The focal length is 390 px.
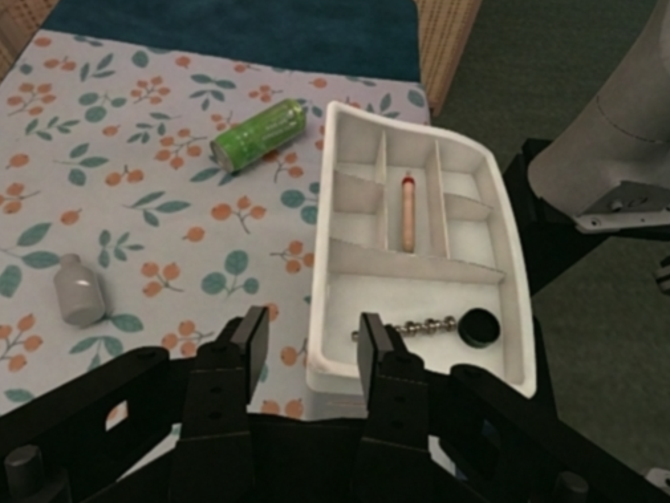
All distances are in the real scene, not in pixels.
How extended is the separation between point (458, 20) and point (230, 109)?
3.785 ft

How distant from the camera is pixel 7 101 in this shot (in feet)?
2.124

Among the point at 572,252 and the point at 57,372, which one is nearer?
the point at 57,372

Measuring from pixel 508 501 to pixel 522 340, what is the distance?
0.202m

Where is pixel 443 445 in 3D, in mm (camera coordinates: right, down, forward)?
(31, 56, 108)

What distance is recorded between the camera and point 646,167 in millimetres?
514

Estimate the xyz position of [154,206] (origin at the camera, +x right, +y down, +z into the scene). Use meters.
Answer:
(-0.262, -0.062, 0.563)

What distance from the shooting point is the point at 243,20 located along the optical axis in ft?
2.644

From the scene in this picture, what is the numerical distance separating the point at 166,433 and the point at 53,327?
467 mm

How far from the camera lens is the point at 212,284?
50.6cm

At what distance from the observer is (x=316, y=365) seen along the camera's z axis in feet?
0.697

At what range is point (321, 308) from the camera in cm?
23.0

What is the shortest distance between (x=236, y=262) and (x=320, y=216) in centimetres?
29.4

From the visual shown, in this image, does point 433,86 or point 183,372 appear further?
point 433,86

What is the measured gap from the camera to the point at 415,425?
0.073 meters

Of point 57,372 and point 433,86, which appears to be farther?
point 433,86

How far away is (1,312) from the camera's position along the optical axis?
18.37 inches
